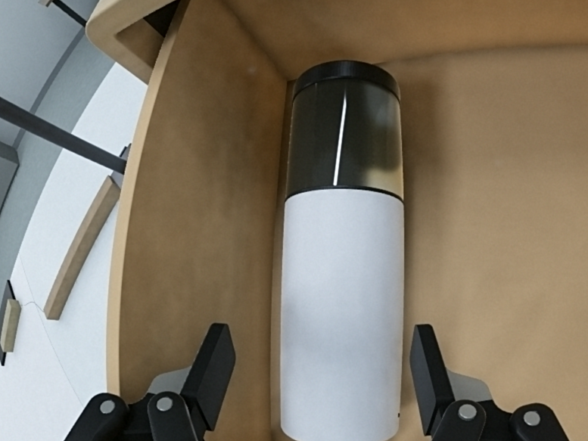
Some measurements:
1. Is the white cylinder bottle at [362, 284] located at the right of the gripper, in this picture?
Yes.
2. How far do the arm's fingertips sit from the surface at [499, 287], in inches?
3.9 inches.
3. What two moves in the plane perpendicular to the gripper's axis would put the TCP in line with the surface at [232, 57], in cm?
Left 5.5 centimeters; up 10.9 centimeters.
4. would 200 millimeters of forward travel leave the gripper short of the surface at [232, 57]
No.
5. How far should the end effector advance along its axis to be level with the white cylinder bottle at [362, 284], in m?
0.011 meters.
